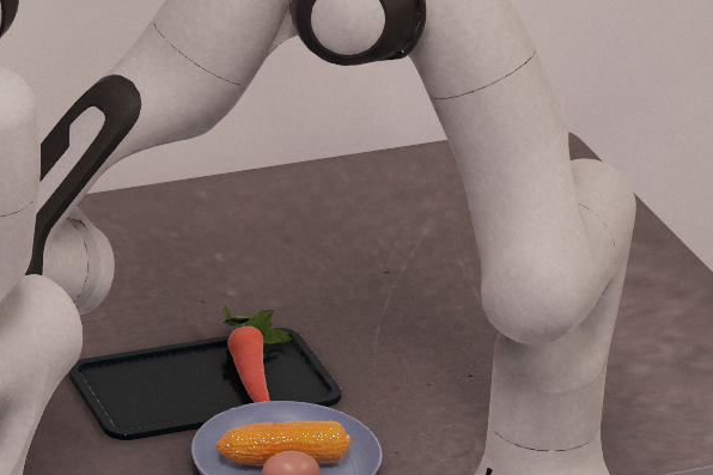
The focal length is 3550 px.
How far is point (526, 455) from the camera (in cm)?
345.9
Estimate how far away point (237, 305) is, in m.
3.984
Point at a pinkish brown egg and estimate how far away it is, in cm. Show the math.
Position in the image: (281, 470)
Endpoints: (262, 472), (319, 472)
Span in the image = 319 - 262 = 57 px
Real span ≈ 5.9 cm
Distance from the camera = focal length · real span / span in the image = 3550 · 5.9 / 57 = 367.5 cm
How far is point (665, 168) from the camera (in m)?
4.501
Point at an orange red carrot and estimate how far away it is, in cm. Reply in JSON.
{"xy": [243, 346], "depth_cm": 384.3}
